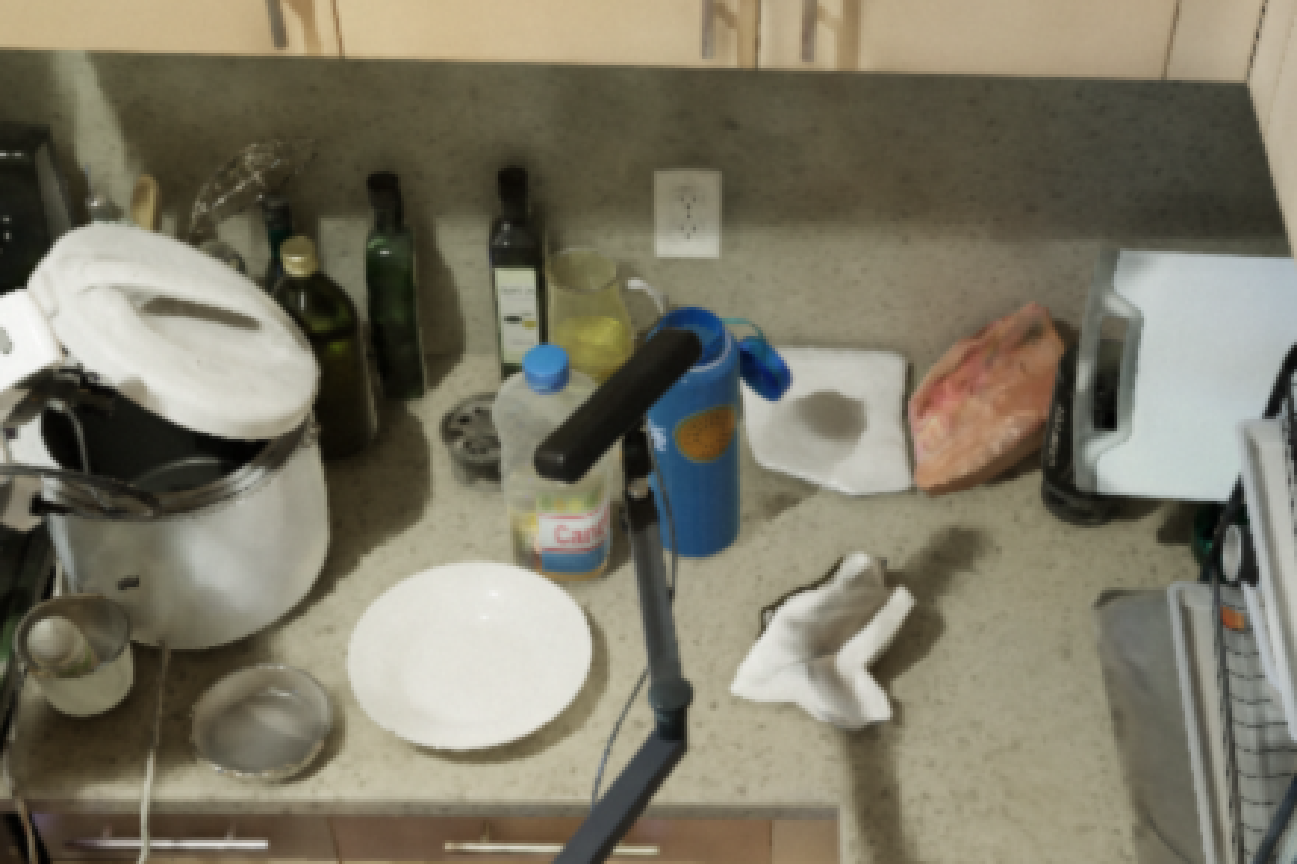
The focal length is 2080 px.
Query: Confirm or deny: the white plate at pixel <514, 653> is wider than 0.4 m. Yes or no?
Result: No
